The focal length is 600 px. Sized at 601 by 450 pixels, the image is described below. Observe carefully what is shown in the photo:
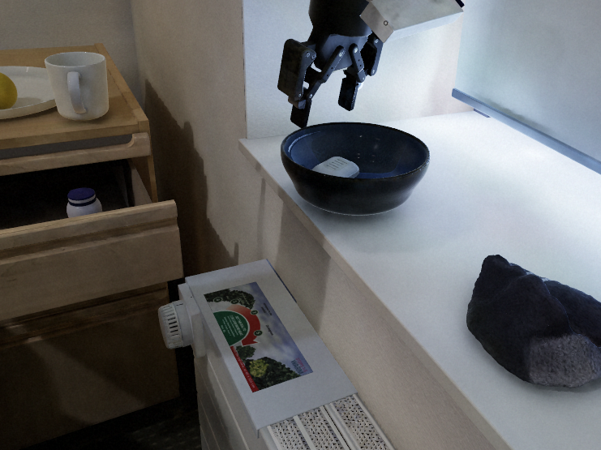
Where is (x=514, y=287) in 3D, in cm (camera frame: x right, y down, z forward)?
(18.8, 5.5, 50.9)

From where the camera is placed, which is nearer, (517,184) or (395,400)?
(395,400)

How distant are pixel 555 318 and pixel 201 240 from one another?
3.312 ft

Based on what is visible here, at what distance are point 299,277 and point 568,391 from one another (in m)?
0.416

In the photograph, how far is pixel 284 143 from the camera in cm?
73.5

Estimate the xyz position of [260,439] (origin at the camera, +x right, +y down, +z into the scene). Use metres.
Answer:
(-0.039, 0.228, 0.660)

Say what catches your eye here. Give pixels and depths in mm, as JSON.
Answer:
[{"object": "dark bowl", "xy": [377, 188], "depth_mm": 655}, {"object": "drawer", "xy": [97, 374], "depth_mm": 1280}, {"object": "white mug", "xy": [88, 79], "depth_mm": 1036}]

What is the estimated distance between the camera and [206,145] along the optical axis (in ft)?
3.844

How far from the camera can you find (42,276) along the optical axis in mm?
930

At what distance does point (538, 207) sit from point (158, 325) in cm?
83.0

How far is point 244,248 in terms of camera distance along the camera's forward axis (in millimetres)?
1054

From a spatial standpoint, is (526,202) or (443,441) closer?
(443,441)

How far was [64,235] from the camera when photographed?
2.993 feet

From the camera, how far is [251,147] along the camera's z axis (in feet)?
2.946

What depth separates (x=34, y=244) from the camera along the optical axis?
912 mm

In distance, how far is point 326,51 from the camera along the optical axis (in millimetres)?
636

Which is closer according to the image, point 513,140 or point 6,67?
point 513,140

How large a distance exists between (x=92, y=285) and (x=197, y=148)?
1.268 ft
